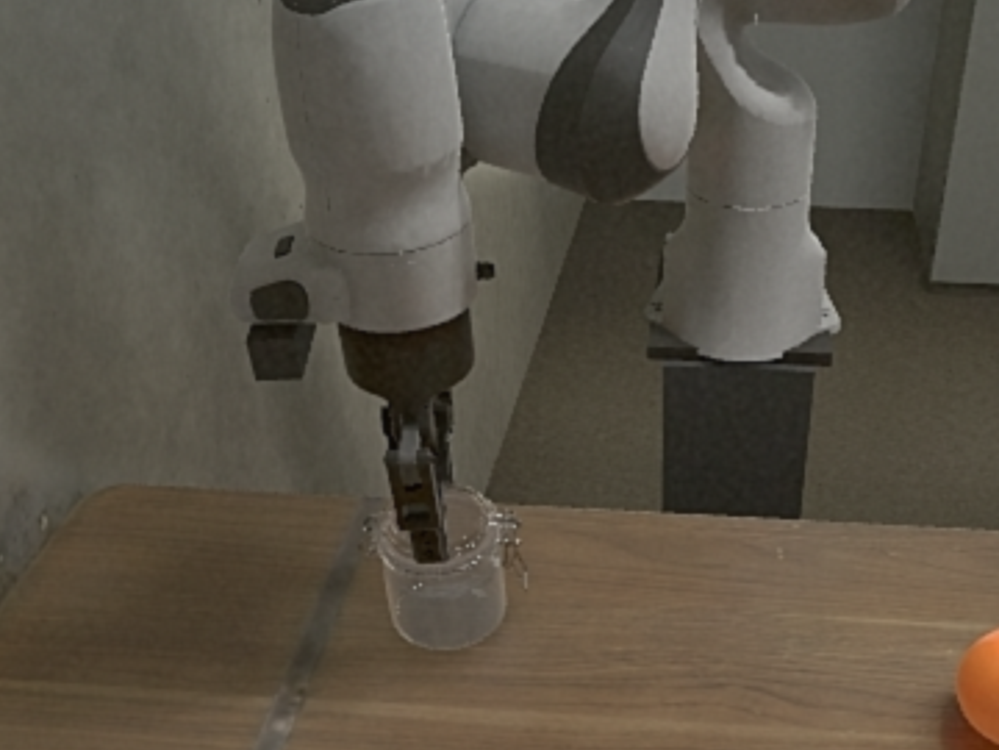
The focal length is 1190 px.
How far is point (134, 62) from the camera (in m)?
0.972
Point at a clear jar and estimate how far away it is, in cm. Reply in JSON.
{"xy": [478, 584], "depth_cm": 78.0}
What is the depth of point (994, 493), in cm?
239.9
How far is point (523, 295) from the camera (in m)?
2.636
